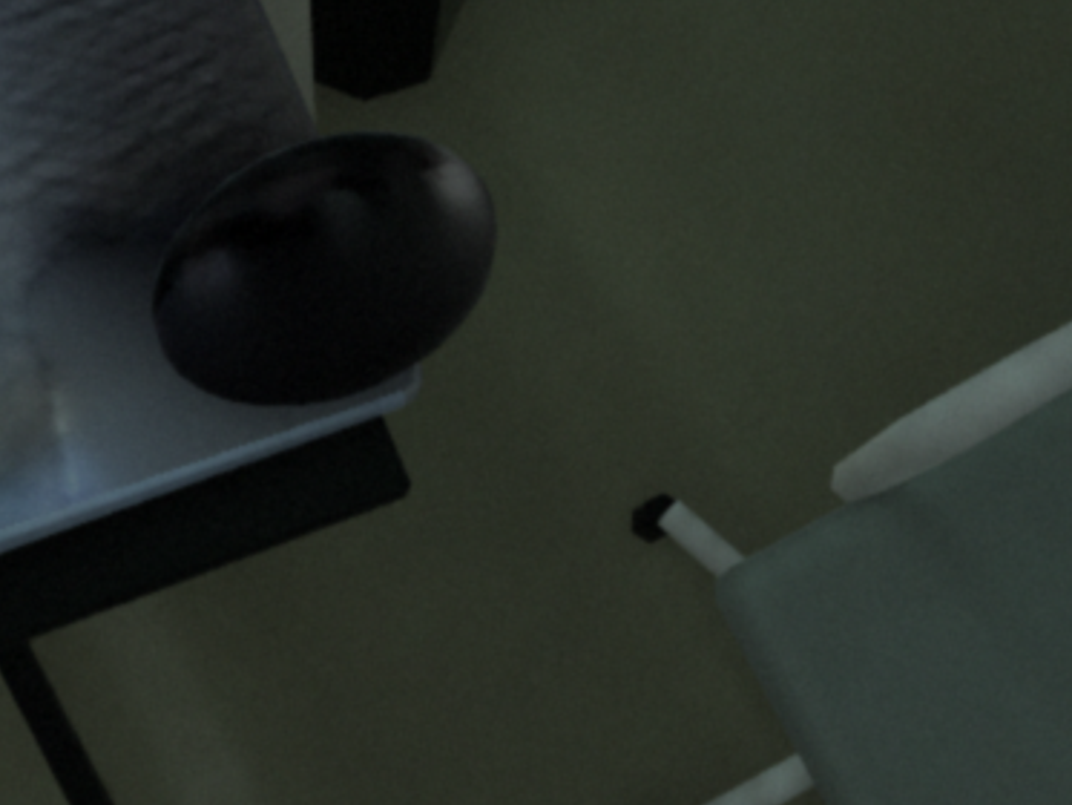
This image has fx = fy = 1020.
the black mouse grip opening (inches)	2.5
the black mouse distance from viewpoint (inches)	9.9
the black mouse measured length (inches)	3.7
